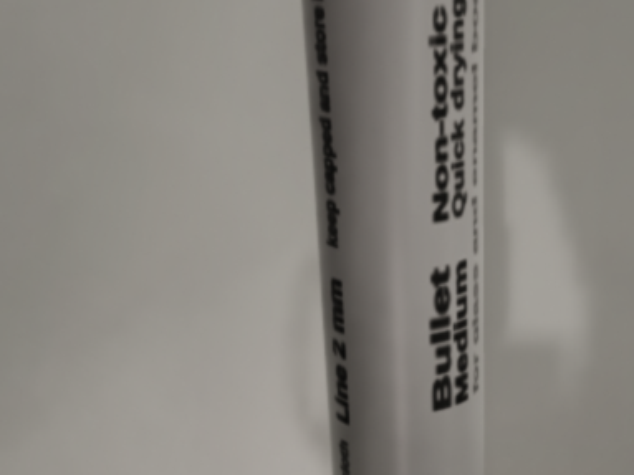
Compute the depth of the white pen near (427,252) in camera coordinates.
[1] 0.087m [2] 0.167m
1
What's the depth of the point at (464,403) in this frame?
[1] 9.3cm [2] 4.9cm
1
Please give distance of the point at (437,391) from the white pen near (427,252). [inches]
0.5in.
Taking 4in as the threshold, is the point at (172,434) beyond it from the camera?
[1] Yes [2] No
1
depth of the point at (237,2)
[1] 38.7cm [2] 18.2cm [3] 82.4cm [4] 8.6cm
2
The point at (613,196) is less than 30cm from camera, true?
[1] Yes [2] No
1
